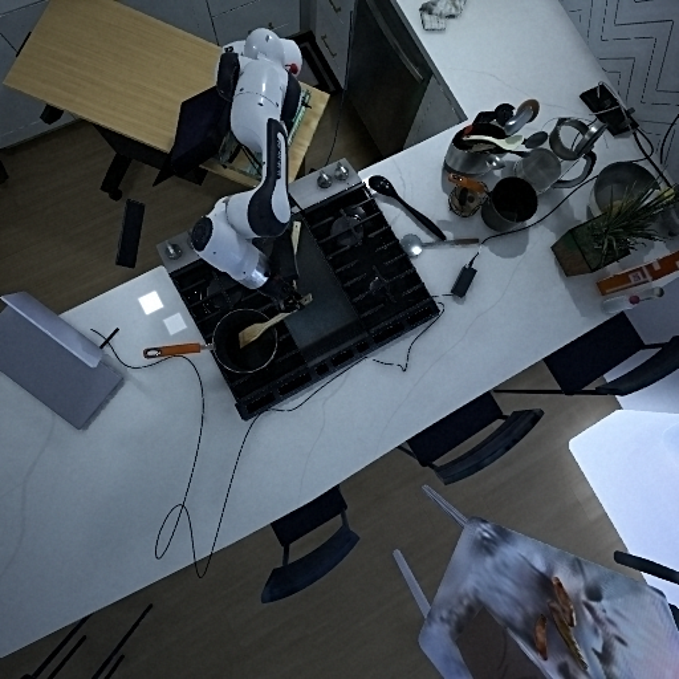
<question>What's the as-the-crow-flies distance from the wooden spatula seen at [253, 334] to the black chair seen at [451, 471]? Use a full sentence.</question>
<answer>Going straight from the wooden spatula seen at [253, 334] to the black chair seen at [451, 471] covers 0.81m.</answer>
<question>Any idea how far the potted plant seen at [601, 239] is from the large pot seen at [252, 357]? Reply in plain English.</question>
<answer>Straight-line distance, the potted plant seen at [601, 239] to the large pot seen at [252, 357]: 1.22m.</answer>
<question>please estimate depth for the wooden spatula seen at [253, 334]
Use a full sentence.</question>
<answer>The camera's distance to the wooden spatula seen at [253, 334] comes out to 1.10m.</answer>
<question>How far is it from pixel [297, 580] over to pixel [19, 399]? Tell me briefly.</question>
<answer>Straight-line distance, pixel [297, 580] to pixel [19, 399]: 1.04m.</answer>
